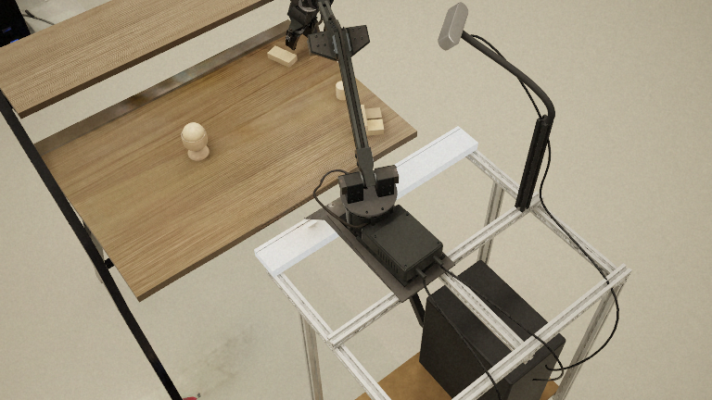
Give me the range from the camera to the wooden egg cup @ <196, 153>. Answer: That's 1.45m.
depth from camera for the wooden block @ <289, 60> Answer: Close to 1.61m.
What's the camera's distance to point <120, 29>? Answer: 1.50m, roughly.
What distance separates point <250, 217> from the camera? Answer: The depth is 1.37m.
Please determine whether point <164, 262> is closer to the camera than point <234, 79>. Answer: yes
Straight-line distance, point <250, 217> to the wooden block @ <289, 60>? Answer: Approximately 0.42m.
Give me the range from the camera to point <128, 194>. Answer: It's 1.40m away.
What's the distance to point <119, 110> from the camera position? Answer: Depth: 1.54m.
